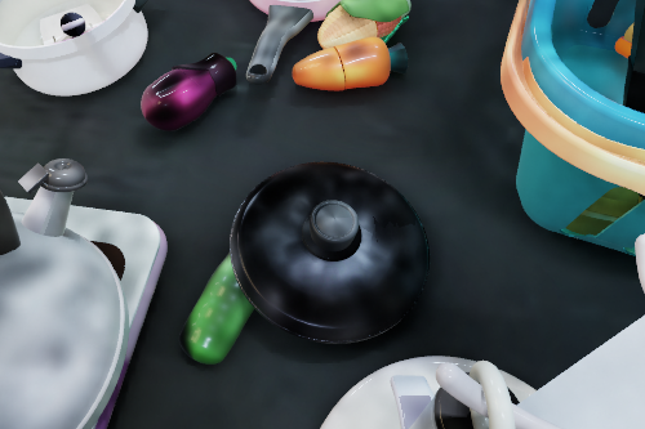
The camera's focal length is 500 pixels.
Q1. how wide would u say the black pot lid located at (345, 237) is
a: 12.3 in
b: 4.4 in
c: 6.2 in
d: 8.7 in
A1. b

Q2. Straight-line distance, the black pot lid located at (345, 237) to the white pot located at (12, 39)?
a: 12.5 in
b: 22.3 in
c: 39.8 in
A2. a

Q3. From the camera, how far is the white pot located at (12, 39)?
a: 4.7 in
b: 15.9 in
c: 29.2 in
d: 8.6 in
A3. b

